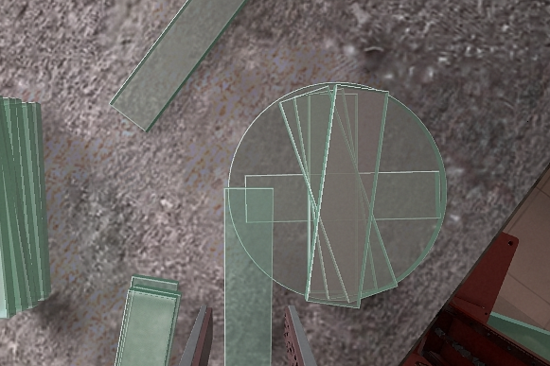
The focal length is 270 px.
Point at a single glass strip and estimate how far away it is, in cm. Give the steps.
Location: (157, 78)
Edge pixels: (165, 29), (204, 58)
Size in the image = √((204 − 165)² + (58 − 29)²) = 49 px
True size ≈ 3.0 cm
Depth = focal length × true size / size in the image = 270 × 3.0 / 49 = 16.5 cm
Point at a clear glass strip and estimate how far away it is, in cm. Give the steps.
Location: (247, 320)
Edge pixels: (224, 281), (272, 281)
Size in the image = 272 − 224 = 48 px
True size ≈ 2.9 cm
Depth = focal length × true size / size in the image = 270 × 2.9 / 48 = 16.3 cm
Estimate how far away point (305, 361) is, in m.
0.115
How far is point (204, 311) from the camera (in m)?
0.151
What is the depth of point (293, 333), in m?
0.134
